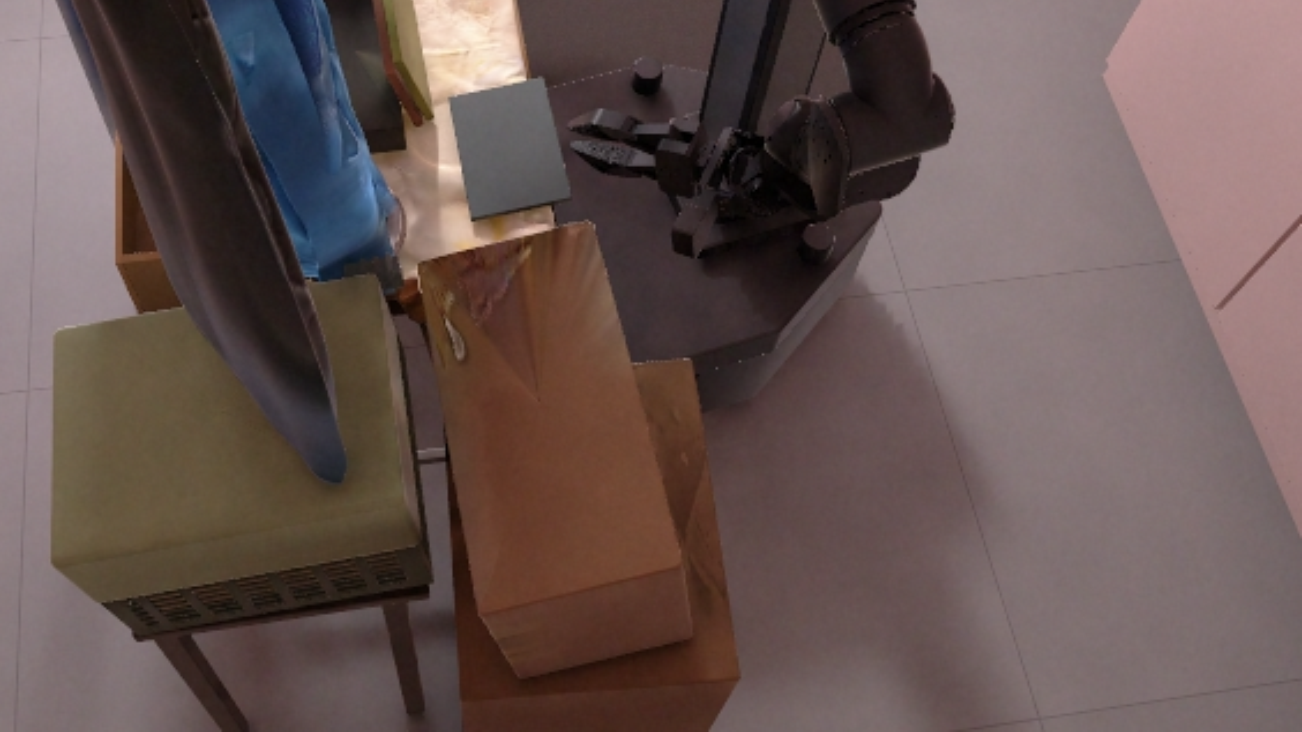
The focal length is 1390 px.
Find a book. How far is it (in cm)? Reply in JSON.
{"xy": [529, 176], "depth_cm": 175.9}
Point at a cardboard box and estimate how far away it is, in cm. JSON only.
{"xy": [608, 569], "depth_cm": 137.1}
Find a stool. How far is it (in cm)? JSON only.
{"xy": [174, 647], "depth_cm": 169.3}
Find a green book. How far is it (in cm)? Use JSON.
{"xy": [407, 38], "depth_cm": 179.0}
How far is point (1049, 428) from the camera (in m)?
2.476
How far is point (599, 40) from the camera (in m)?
2.864
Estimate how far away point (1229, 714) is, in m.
2.239
